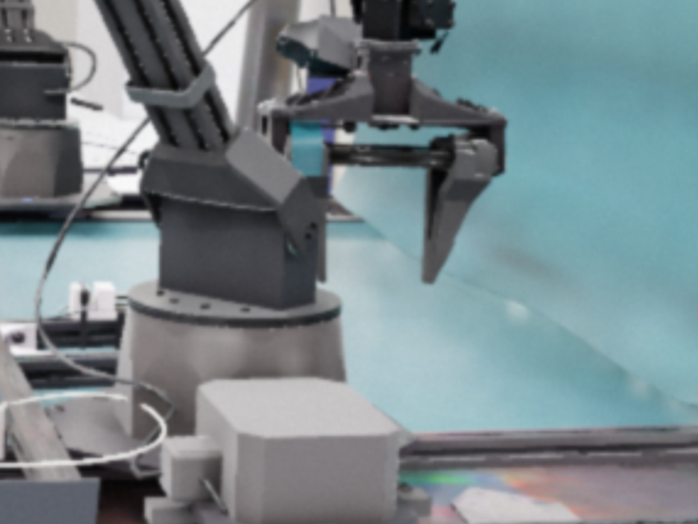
<question>Let me know how far beyond pixel (586, 456) pixel (407, 231) sits along the viewing direction. Answer in mm.</question>
<answer>757 millimetres.</answer>
<question>From where this photo was taken, how far away is pixel (464, 35)? Answer in mm.</question>
<answer>1913 millimetres.</answer>
<question>Next, the distance between pixel (322, 184) and pixel (74, 419). Answer in mm.</question>
<answer>212 millimetres.</answer>
<question>From where the camera stands, is pixel (322, 184) or pixel (344, 277) closer?</question>
<answer>Pixel (322, 184).</answer>
<question>camera to pixel (74, 419) distance pls
Answer in mm.</question>
<answer>1070 millimetres.</answer>
<question>From the camera's point of view, is pixel (606, 500) more than 700 millimetres away?</question>
<answer>Yes.</answer>
<question>Tell me how far it is between pixel (464, 35) and pixel (606, 500). Answer in mm.</question>
<answer>874 millimetres.</answer>
